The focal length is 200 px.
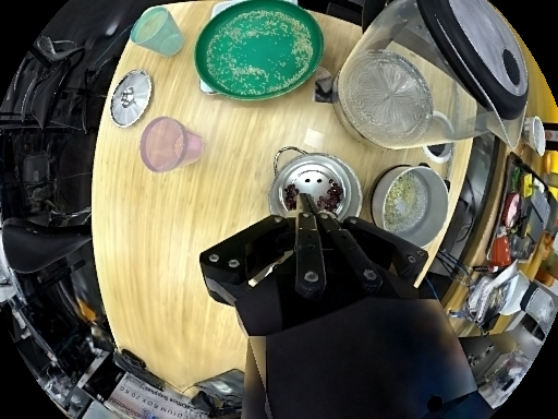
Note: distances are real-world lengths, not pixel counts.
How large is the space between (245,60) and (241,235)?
26.7 centimetres

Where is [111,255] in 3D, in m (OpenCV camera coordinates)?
(-0.401, 0.111, 0.367)

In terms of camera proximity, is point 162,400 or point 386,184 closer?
point 386,184

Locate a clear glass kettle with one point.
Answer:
[396,92]

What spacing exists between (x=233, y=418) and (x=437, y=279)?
1.597 metres

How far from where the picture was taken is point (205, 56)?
23.5cm

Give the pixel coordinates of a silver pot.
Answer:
[296, 167]

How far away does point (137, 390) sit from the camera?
507mm

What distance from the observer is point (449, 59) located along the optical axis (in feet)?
0.209

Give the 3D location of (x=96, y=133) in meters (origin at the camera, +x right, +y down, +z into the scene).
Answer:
(-1.436, -0.596, 1.074)

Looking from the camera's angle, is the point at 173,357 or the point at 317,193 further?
the point at 173,357

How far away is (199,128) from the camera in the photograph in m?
0.293

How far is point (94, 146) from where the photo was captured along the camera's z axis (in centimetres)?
110.0

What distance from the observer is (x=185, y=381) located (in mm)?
475

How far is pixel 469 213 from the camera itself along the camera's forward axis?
3.292ft

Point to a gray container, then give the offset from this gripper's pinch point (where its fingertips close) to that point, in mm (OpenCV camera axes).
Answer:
(428,216), offset (232, 17, 107)

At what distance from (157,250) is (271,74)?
36.9 cm

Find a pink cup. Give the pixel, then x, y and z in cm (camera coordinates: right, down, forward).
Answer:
[184,147], at (-11.5, -7.5, 22.4)

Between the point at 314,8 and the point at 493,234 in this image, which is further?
the point at 493,234

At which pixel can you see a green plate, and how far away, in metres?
(306, 20), 0.208 metres

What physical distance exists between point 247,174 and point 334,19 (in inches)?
12.36

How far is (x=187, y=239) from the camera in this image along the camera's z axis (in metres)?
0.338
